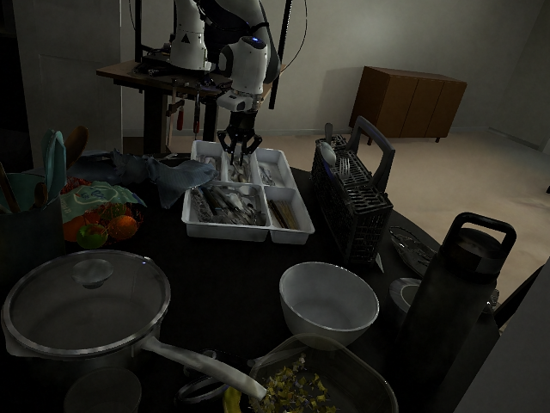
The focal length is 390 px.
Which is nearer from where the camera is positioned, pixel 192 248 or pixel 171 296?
pixel 171 296

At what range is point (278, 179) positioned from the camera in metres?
1.177

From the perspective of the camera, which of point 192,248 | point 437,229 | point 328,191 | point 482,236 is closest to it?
point 482,236

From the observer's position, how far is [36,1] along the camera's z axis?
5.889ft

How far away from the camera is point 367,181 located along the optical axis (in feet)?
2.942

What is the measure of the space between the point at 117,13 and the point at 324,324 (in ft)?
6.099

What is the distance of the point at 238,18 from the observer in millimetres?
1850

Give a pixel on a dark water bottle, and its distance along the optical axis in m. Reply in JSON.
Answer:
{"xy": [453, 288], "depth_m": 0.505}

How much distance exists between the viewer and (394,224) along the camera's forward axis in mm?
1056

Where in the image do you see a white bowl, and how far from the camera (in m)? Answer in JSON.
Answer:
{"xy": [339, 317], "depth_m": 0.685}

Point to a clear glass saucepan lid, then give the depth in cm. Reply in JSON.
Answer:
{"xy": [73, 306], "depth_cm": 47.8}

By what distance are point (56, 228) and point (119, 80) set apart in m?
1.224

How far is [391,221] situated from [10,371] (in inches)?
34.89

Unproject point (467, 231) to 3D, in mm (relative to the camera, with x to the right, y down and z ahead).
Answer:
(258, 34, 522)

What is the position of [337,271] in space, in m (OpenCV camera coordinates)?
(0.112, 0.116, 0.695)

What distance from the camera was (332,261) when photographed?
33.40 inches

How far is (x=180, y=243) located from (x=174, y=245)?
15 mm

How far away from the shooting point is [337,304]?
2.292 ft

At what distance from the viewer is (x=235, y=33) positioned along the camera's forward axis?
188.9 cm

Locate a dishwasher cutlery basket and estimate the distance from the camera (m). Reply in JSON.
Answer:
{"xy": [339, 206], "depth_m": 0.895}

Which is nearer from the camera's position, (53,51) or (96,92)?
(53,51)
